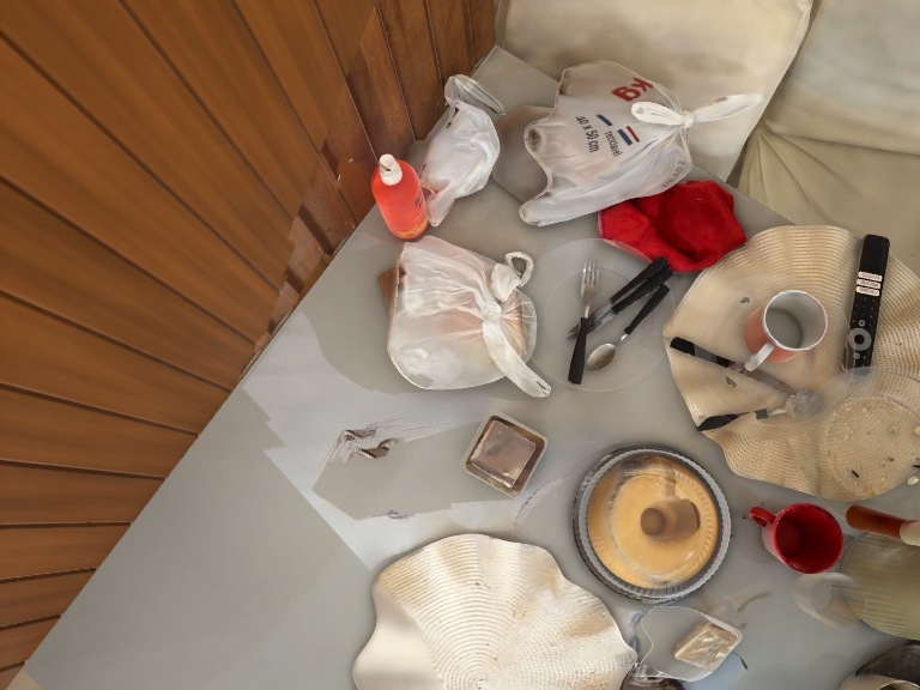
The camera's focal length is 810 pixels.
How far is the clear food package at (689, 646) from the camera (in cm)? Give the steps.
True size ≈ 8.9 cm
Edges: (686, 680), (693, 609)
Size in pixels = √((693 − 686)² + (680 − 609)²) = 71 px
Distance = focal length × true size ÷ size in pixels = 810 × 8.9 ÷ 71 = 101.5 cm
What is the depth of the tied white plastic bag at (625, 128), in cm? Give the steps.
True size ≈ 19.9 cm
Edges: (605, 61), (645, 196)
Size in pixels = √((645 − 605)² + (196 − 61)²) = 141 px
Distance = focal length × true size ÷ size in pixels = 810 × 19.9 ÷ 141 = 114.3 cm
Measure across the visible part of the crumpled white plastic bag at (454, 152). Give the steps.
True size ≈ 10.7 cm
Edges: (430, 138), (489, 174)
Size in pixels = √((489 − 430)² + (174 − 138)²) = 69 px
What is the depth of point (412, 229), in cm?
119.7
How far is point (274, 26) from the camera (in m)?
0.78
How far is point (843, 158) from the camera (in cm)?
154.6
